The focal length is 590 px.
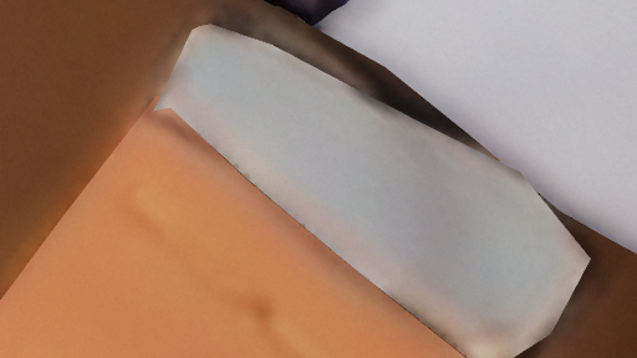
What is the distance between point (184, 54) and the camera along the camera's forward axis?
0.942 ft

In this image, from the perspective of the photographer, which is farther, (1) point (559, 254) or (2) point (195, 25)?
(2) point (195, 25)

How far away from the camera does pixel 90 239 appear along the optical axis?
0.27m

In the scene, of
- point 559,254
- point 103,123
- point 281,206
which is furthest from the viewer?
point 103,123

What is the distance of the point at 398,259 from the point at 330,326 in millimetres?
41

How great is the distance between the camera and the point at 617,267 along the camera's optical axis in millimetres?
244

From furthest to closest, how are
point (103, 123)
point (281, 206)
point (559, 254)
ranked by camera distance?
point (103, 123), point (281, 206), point (559, 254)

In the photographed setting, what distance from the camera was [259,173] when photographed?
26.8 centimetres

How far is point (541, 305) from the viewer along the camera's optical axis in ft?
0.78

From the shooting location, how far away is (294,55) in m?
0.28

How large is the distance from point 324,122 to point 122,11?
0.385ft

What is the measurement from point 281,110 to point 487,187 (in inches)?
3.89

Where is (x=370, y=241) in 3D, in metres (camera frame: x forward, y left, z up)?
(0.255, -0.022, -0.027)

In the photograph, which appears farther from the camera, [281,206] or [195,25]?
[195,25]

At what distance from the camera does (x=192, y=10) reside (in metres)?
0.29

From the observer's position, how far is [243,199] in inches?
10.38

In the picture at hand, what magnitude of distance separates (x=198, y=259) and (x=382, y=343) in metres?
0.09

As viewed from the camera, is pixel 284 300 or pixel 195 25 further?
pixel 195 25

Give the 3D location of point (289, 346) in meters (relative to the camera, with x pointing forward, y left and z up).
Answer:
(0.244, 0.012, -0.070)

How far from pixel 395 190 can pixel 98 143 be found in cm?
14.6

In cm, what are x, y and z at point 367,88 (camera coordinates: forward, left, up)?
(27.3, -2.3, 4.2)

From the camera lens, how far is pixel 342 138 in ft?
0.87
